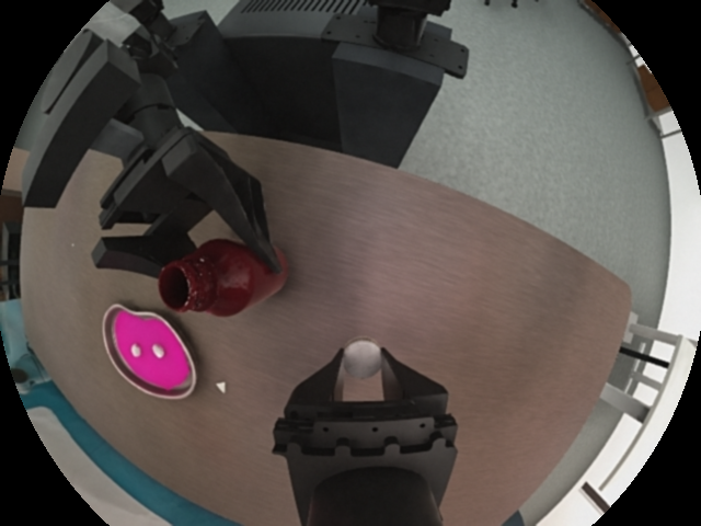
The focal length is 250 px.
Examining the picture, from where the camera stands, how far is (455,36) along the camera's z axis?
91.4 centimetres

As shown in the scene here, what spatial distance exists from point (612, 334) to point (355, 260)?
1.548ft

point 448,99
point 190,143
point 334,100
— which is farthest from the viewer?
point 448,99

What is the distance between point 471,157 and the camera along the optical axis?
37.47 inches

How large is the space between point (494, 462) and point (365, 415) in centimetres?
37.2

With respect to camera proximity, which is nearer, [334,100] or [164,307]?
[164,307]

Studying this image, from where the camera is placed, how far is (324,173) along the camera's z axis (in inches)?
9.27

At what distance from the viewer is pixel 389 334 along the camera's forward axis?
0.242 meters

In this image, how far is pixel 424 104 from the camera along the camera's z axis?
28.0 centimetres

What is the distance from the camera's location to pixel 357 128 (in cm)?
41.6

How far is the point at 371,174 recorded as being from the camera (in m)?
0.235

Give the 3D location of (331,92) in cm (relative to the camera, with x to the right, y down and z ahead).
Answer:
(-4.7, -41.5, 49.9)

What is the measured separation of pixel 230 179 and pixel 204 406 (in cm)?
29.2

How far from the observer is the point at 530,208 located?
95.7cm

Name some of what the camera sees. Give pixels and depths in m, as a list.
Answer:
- dark red bottle (239, 278): 0.138 m
- kidney shaped tray (110, 315): 0.233 m

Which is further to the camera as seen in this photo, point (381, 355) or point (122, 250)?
point (381, 355)

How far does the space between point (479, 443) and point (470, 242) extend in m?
0.281

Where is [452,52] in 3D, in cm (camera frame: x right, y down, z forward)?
(13.8, -28.5, 22.5)
